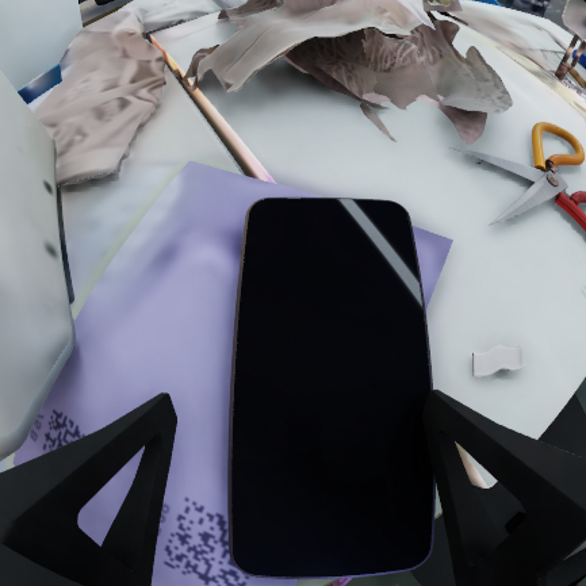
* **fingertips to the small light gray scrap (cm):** 9.3 to the right / 0.2 up / 1.7 forward
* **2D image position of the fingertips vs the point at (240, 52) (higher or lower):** lower
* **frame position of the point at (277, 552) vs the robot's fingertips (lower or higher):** lower
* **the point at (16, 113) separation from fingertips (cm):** 23.8
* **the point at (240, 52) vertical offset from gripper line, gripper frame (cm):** 16.2 up
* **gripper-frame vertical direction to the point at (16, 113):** up
